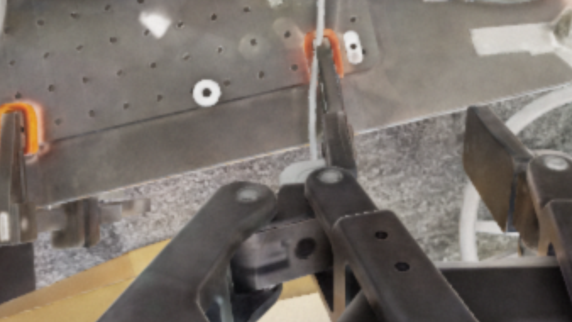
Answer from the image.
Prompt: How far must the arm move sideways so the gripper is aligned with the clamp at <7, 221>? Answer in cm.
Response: 22.4 cm to the left

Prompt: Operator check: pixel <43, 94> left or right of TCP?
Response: left

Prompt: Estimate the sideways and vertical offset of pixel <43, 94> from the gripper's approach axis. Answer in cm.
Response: 21.8 cm to the left / 7.4 cm down

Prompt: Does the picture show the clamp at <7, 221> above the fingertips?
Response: no

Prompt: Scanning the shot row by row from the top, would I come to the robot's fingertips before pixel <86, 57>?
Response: no

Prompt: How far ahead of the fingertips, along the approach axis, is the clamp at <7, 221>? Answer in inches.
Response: approx. 6.6 in

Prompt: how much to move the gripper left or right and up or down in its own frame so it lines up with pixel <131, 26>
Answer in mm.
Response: 154 mm to the left / 30 mm down

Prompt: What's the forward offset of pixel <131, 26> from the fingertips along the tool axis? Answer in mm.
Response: approx. 259 mm

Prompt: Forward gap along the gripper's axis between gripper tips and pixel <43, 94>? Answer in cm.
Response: approx. 23.8 cm

